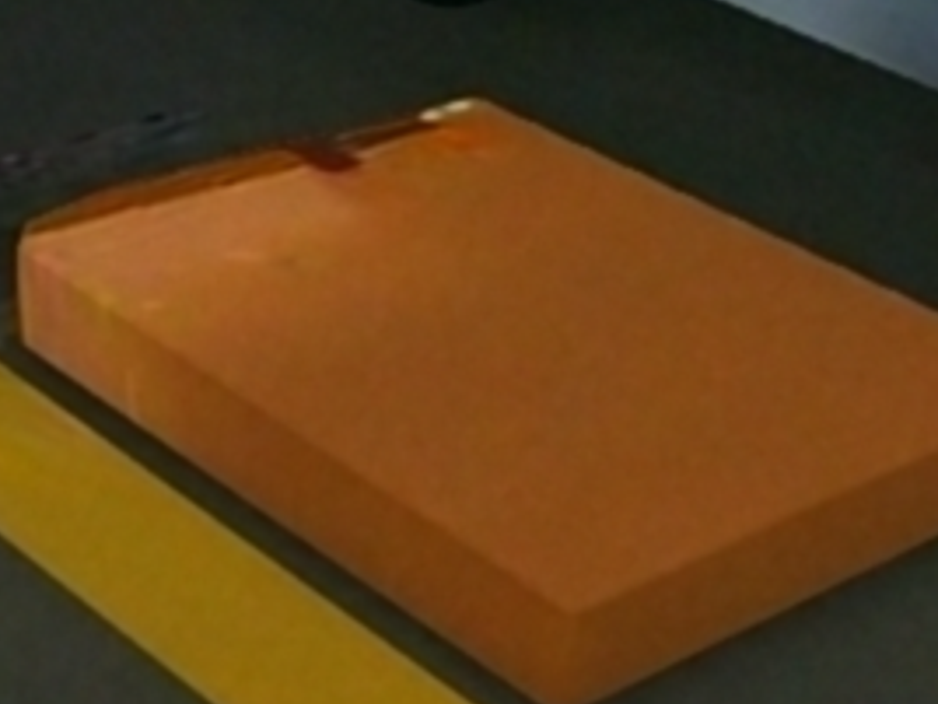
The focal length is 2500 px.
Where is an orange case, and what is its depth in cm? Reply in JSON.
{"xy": [505, 355], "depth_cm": 70.7}
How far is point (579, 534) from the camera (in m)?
0.635
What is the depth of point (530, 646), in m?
0.621
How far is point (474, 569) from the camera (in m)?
0.627
